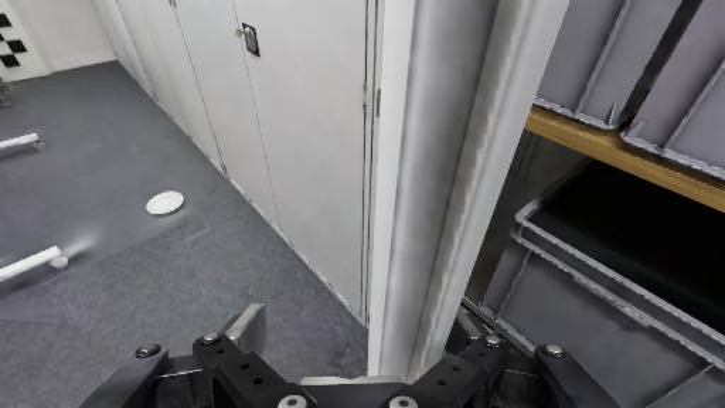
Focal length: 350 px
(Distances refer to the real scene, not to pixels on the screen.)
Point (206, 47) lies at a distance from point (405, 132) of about 162.7 cm.
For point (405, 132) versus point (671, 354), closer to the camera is point (405, 132).
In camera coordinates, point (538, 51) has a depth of 6.8 cm.
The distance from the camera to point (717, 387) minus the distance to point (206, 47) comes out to -91.8 cm.
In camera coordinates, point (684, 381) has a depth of 54.9 cm.
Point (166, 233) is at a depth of 181.9 cm.
